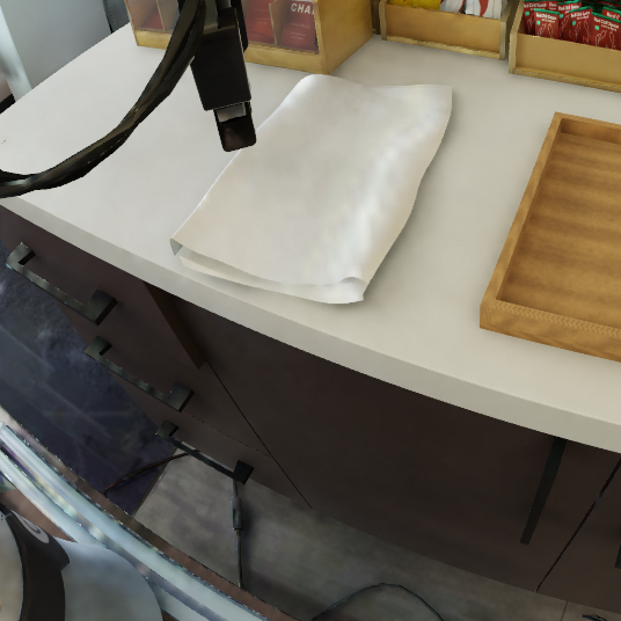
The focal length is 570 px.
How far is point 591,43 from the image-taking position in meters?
0.493

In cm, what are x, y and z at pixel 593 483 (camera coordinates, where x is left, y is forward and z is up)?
(-23.1, 43.3, -15.8)

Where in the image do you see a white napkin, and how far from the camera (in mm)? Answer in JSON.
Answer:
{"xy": [331, 181], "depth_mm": 492}

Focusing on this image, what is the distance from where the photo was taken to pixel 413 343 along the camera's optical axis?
37.6cm

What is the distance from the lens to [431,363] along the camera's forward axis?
36.4 cm

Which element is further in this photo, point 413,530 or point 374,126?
point 413,530

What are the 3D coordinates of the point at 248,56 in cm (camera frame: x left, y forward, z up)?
(9.0, 66.4, 30.9)

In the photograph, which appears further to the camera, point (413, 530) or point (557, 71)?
point (413, 530)

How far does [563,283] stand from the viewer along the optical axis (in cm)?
36.8

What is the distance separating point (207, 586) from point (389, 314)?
245mm

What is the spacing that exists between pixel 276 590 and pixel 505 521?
26.23 inches

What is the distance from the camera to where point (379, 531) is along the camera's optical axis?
0.969 metres

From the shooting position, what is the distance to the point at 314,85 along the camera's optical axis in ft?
1.875

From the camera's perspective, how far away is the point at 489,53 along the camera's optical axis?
1.904ft

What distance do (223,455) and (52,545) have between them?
2.668ft

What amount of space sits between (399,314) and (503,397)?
0.093m

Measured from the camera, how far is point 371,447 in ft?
2.003
